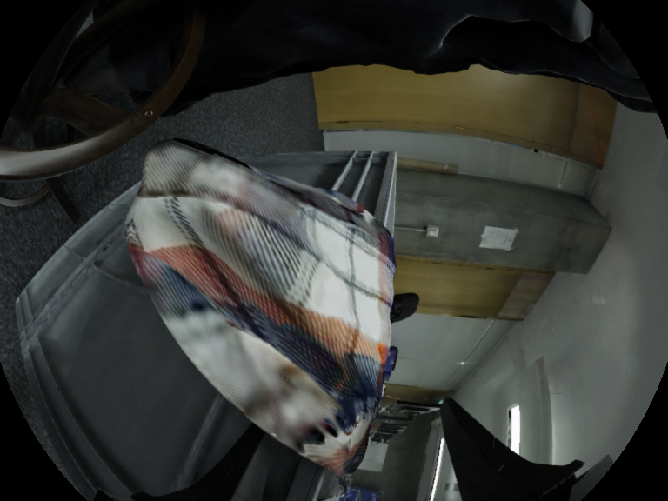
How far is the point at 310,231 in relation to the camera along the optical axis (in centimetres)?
12.7

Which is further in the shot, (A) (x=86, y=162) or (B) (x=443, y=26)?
(B) (x=443, y=26)

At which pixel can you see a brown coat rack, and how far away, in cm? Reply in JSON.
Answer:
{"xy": [117, 133], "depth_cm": 10.9}

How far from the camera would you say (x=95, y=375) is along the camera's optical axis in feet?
0.41

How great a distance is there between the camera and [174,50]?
7.05 inches

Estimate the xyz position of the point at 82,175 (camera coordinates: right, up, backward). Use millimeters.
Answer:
(-665, 199, -368)

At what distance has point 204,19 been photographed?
0.14 metres

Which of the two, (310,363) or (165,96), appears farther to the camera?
(165,96)

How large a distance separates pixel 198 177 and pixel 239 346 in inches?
3.09

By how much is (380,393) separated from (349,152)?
1.356 feet

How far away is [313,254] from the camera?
0.11 m

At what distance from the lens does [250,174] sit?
0.405 ft

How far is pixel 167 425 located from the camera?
107 mm

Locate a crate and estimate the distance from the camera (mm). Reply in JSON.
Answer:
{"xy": [78, 250], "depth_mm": 308}

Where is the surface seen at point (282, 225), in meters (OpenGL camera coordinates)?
(-0.024, 0.011, -0.109)

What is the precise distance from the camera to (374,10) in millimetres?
123

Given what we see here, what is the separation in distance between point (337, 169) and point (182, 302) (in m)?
0.34

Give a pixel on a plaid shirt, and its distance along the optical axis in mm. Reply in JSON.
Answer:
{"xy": [222, 285], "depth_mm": 103}

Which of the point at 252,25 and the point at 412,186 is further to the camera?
the point at 412,186

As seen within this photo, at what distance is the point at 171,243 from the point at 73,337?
26.1 centimetres
